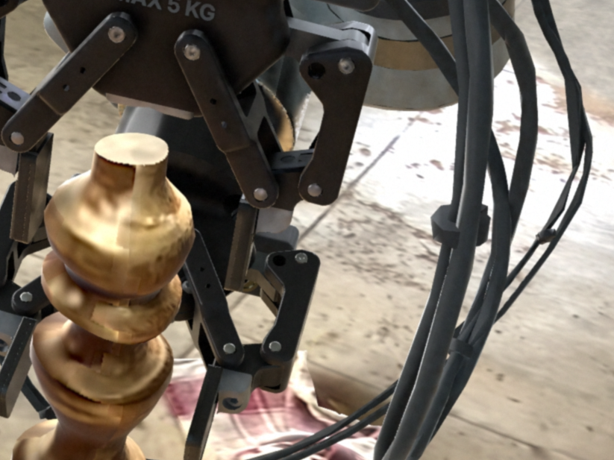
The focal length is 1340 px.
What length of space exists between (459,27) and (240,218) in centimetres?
20.5

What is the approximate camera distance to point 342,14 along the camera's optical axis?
2.141 ft

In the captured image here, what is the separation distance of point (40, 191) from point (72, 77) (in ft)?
0.200

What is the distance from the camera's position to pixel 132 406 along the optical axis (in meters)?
0.500

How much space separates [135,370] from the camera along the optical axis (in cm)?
51.0

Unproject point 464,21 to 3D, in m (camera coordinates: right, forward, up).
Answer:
(0.033, 0.279, 0.043)

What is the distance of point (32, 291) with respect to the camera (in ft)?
1.821

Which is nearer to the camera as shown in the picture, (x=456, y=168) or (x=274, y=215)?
(x=456, y=168)

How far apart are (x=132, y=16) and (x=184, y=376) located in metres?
0.740

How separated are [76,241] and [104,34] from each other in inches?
3.04

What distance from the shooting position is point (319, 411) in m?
1.127

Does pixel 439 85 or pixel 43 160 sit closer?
pixel 43 160

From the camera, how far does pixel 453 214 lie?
29.2 cm

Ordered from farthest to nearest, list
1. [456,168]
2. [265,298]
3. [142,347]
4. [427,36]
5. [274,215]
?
[265,298] → [142,347] → [274,215] → [427,36] → [456,168]

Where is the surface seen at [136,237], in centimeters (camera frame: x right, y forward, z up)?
(-6.0, 47.1, -0.3)

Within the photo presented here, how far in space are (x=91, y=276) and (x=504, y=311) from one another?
232 mm

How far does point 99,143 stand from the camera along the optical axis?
0.485 metres

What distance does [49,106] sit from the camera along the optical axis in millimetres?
457

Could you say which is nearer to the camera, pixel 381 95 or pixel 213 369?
pixel 213 369

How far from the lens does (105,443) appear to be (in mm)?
520

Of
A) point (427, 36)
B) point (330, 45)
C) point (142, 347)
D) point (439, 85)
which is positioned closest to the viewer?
point (427, 36)

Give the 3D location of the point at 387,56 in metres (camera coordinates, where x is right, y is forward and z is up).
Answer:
(0.039, 0.653, 0.084)

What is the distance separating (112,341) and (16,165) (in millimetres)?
74
